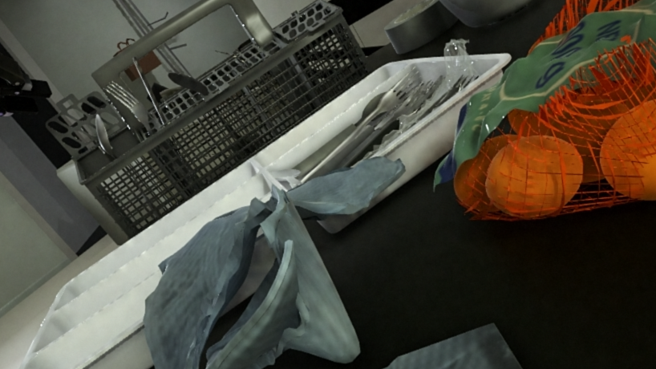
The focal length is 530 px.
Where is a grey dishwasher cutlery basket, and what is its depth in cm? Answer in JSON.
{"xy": [91, 173], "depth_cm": 79.7}
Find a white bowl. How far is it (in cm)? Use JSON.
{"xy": [494, 1], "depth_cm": 71.6}
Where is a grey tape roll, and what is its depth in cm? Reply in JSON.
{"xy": [421, 17], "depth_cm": 88.3}
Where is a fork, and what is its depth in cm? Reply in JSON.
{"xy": [388, 96], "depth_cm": 58.3}
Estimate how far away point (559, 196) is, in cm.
27.9
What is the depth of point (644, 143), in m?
0.255
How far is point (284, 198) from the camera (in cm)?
27.2
